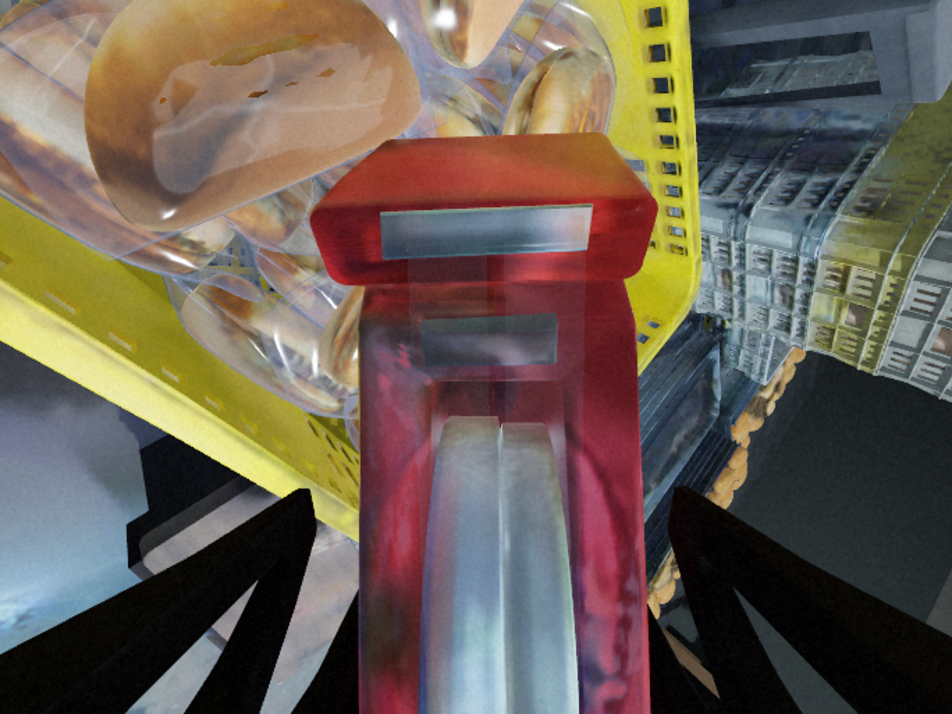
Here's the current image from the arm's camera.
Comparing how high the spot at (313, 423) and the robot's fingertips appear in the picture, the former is higher.
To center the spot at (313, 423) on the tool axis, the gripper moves 153 mm to the left and 142 mm down.
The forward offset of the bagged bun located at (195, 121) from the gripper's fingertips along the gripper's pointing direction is 87 mm.
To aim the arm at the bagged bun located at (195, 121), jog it 112 mm to the left and 93 mm up.
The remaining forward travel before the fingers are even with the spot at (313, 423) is 231 mm.
